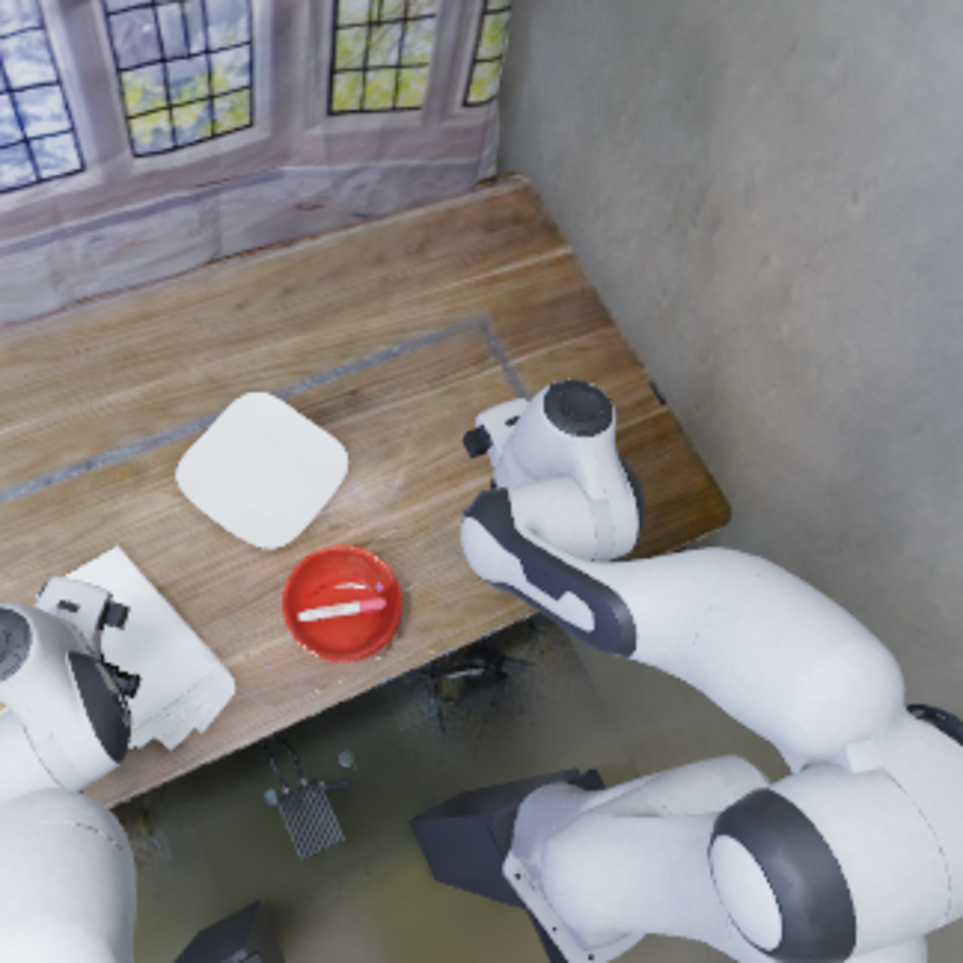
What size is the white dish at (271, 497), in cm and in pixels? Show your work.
Physical span ≈ 21.4 cm
Edges: (220, 525), (302, 416)
Apparent span = √((302 − 220)² + (525 − 416)²) = 136 px
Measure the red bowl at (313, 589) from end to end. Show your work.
Physical span ≈ 16.6 cm
Edges: (341, 543), (341, 662)
Apparent span = 662 − 543 = 119 px
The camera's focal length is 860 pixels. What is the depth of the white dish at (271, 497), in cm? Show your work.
Distance from the camera = focal length × physical span / apparent span = 860 × 21.4 / 136 = 135.3 cm
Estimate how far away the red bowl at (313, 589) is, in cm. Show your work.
Distance from the camera = focal length × physical span / apparent span = 860 × 16.6 / 119 = 120.0 cm
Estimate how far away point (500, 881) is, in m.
1.297
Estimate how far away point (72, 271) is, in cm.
129.6
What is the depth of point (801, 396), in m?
1.185
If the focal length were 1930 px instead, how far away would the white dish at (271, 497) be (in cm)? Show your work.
Distance from the camera = focal length × physical span / apparent span = 1930 × 21.4 / 136 = 303.7 cm
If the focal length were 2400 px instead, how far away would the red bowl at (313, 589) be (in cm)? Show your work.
Distance from the camera = focal length × physical span / apparent span = 2400 × 16.6 / 119 = 334.8 cm
